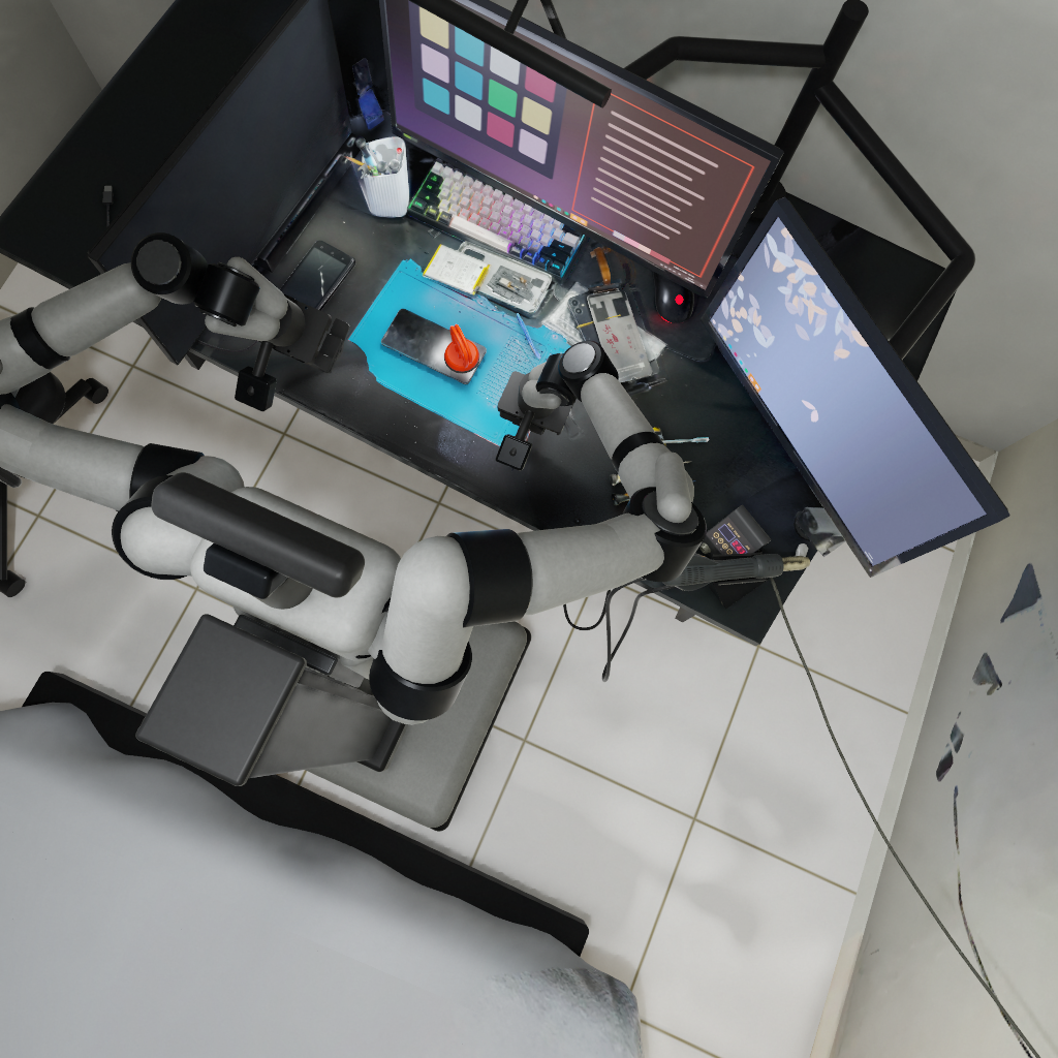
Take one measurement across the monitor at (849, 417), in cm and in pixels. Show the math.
Actual size ≈ 46.1 cm
Edges: (738, 259), (941, 546)
Size in pixels = sqrt((941 - 738)^2 + (546 - 259)^2) = 352 px
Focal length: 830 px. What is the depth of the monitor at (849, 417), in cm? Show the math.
Distance from the camera = focal length * actual size / size in pixels = 830 * 46.1 / 352 = 108.7 cm
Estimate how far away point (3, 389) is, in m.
0.898
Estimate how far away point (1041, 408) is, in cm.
191.4
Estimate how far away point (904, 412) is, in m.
0.985
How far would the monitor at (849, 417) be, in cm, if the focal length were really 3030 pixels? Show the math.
Distance from the camera = focal length * actual size / size in pixels = 3030 * 46.1 / 352 = 396.8 cm
